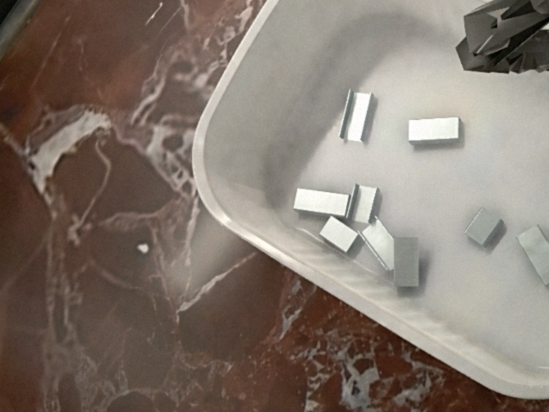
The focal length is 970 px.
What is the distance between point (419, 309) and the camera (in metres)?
0.500

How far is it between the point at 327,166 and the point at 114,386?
17.9 centimetres

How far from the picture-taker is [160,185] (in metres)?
0.588

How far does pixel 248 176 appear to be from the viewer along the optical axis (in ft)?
1.784

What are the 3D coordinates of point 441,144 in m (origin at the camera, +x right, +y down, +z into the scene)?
(0.091, -0.034, 0.519)

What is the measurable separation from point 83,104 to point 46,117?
2.8cm

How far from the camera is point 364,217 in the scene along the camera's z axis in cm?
52.7

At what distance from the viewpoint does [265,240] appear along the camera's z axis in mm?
479

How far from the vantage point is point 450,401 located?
491 millimetres

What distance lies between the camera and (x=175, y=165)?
0.587 meters

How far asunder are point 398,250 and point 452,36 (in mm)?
123

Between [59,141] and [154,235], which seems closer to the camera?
[154,235]

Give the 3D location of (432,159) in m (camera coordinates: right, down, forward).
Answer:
(0.086, -0.025, 0.519)

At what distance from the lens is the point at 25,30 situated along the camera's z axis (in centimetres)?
65.6

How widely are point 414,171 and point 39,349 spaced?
25.2cm

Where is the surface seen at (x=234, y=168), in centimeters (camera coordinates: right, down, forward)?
(-2.2, -2.1, 53.5)

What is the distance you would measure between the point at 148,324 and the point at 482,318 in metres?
0.198

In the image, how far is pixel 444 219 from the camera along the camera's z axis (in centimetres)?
50.9

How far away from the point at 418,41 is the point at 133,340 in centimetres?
23.8
